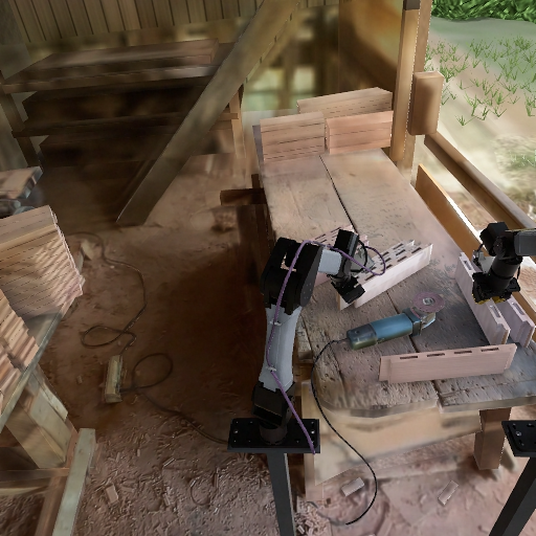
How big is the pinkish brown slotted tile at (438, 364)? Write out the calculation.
Physical span ≈ 33.1 cm
Edges: (379, 370), (512, 357)
Span in pixels = √((512 - 379)² + (370 - 357)²) = 134 px
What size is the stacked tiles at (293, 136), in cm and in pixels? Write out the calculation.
Physical span ≈ 31.8 cm
Edges: (261, 141), (324, 133)
Span in pixels = √((324 - 261)² + (141 - 133)²) = 64 px
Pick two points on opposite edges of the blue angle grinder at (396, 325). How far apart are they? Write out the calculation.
Physical span ≈ 28.0 cm
Edges: (351, 349), (443, 301)
Span in pixels = √((443 - 351)² + (349 - 301)²) = 104 px
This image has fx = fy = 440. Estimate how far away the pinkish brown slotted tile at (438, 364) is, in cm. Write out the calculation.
Distance from the camera = focal length · physical span / span in pixels = 440 · 33.1 / 134 = 108.7 cm
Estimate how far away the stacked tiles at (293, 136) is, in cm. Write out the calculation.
Distance from the camera = focal length · physical span / span in pixels = 440 · 31.8 / 64 = 218.6 cm
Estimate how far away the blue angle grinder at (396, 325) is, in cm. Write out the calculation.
Distance from the camera = focal length · physical span / span in pixels = 440 · 28.0 / 104 = 118.5 cm
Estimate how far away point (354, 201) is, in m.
1.834
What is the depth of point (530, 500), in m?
1.080
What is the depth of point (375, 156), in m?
2.164
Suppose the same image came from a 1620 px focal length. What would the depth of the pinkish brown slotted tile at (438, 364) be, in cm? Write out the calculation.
Distance from the camera = focal length · physical span / span in pixels = 1620 · 33.1 / 134 = 400.2 cm
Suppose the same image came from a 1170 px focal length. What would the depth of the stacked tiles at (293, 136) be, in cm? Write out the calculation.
Distance from the camera = focal length · physical span / span in pixels = 1170 · 31.8 / 64 = 581.3 cm
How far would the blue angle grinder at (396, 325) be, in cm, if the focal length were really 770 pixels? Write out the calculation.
Distance from the camera = focal length · physical span / span in pixels = 770 · 28.0 / 104 = 207.3 cm
